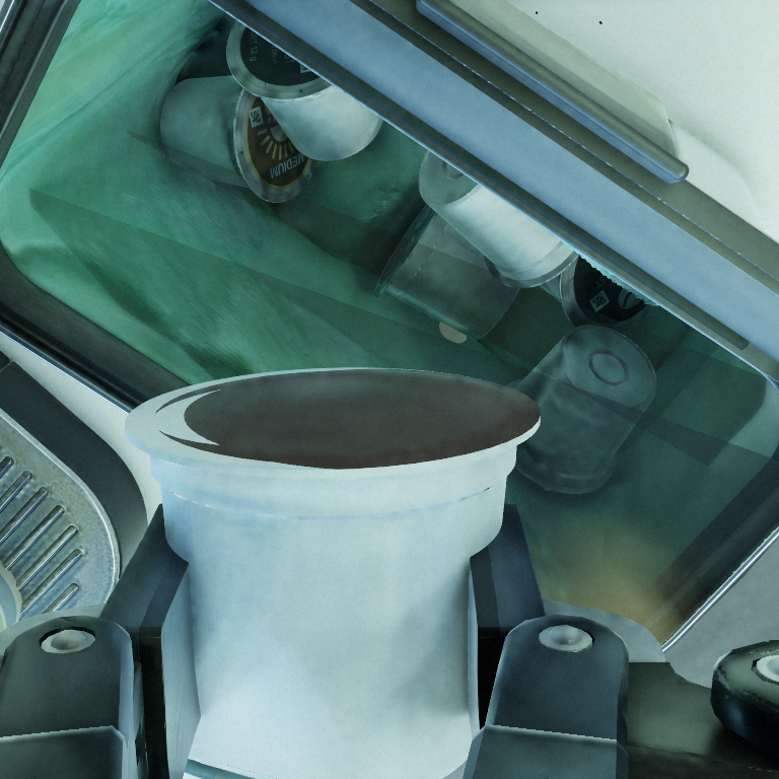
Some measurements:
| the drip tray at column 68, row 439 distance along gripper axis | 16 in. |
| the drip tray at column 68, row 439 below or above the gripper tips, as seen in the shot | Above. |
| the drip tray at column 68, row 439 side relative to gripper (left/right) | Left. |
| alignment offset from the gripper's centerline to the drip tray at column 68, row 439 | 6 in to the left, then 4 in down. |
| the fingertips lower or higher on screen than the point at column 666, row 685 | Higher. |
